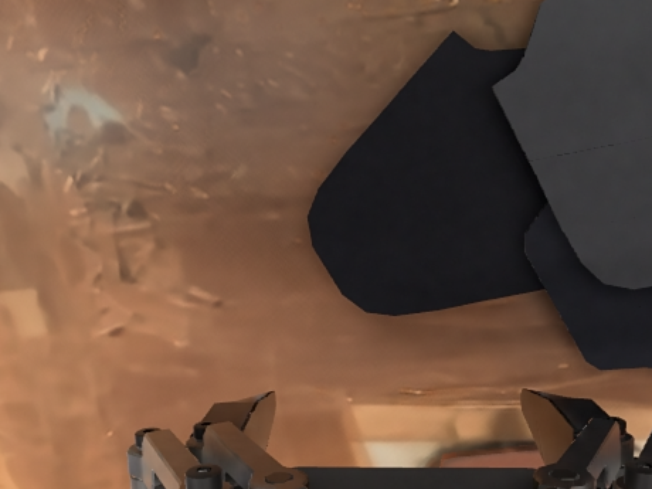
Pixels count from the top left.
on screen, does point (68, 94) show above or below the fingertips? above
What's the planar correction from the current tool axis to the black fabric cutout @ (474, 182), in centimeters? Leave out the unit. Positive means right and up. [3.2, 7.4]
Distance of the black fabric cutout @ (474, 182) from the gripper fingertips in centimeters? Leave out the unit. 9.4
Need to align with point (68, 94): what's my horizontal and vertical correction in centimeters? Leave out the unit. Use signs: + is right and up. [-13.0, 10.9]
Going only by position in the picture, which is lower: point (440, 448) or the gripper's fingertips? point (440, 448)
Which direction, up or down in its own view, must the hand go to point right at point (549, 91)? up
